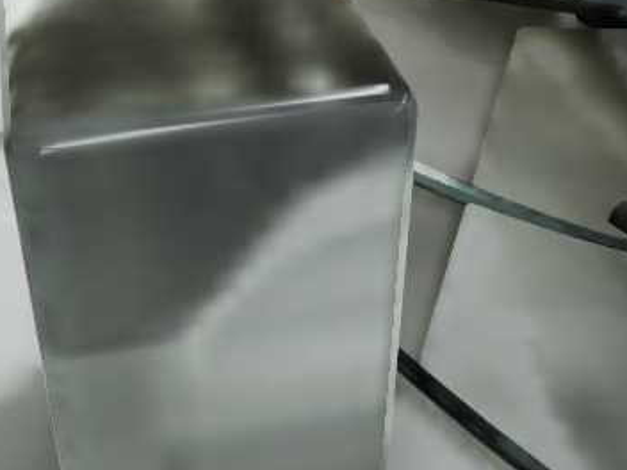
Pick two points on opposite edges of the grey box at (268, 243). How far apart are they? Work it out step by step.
True span ≈ 5.8 cm
Edge pixels: (23, 264), (407, 232)
Span in pixels = sqrt((407 - 23)^2 + (264 - 232)^2) = 385 px
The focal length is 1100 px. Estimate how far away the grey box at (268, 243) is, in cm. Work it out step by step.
Depth = focal length * true span / span in pixels = 1100 * 5.8 / 385 = 16.6 cm
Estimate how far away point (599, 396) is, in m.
0.221
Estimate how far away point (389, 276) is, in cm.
17.6
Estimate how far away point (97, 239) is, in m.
0.158
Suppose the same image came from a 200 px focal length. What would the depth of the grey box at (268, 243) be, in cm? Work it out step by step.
Depth = focal length * true span / span in pixels = 200 * 5.8 / 385 = 3.0 cm
